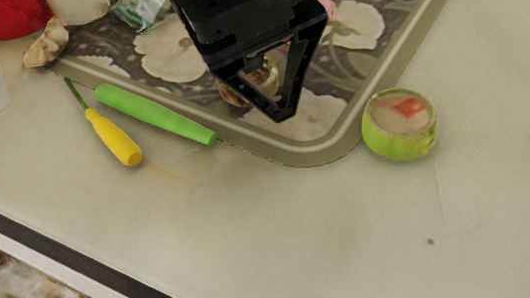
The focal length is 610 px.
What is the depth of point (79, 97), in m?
0.470
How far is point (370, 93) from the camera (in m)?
0.462
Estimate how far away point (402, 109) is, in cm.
42.3
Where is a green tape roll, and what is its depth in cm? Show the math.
Pixel: (402, 123)
Endpoints: (362, 124), (437, 124)
Span in pixels = 437 - 362 = 75 px
True span ≈ 5.0 cm
Distance from the camera = focal length * true span / span in pixels = 610 * 5.0 / 75 = 40.7 cm
